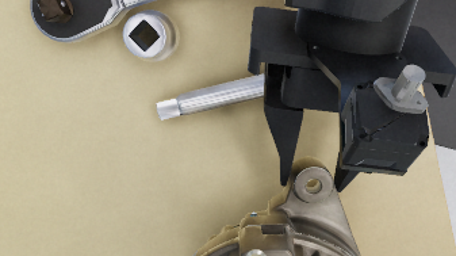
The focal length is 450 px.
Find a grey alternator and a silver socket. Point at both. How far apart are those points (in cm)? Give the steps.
Grey alternator: at (328, 225), depth ≈ 28.6 cm
Silver socket: at (164, 33), depth ≈ 27.7 cm
Offset in the image plane ≈ 15.7 cm
Depth offset = 28.6 - 27.7 = 0.9 cm
Distance = sqrt(offset in the image plane^2 + depth offset^2) = sqrt(15.7^2 + 0.9^2) = 15.7 cm
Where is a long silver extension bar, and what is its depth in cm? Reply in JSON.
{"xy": [188, 102], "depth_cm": 30.9}
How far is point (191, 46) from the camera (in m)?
0.315
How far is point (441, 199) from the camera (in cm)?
34.5
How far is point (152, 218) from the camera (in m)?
0.347
